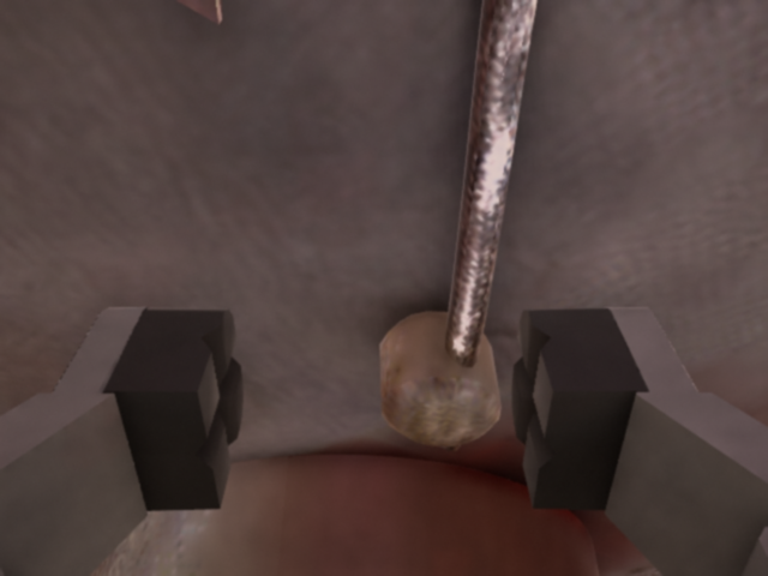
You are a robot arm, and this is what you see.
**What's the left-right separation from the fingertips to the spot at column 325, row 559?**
Left 10 mm.

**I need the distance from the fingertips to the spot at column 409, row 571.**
Around 56 mm.

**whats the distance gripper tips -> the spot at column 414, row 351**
Around 10 mm.

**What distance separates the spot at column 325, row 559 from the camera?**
Around 125 mm.

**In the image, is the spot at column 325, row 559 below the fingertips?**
Yes.

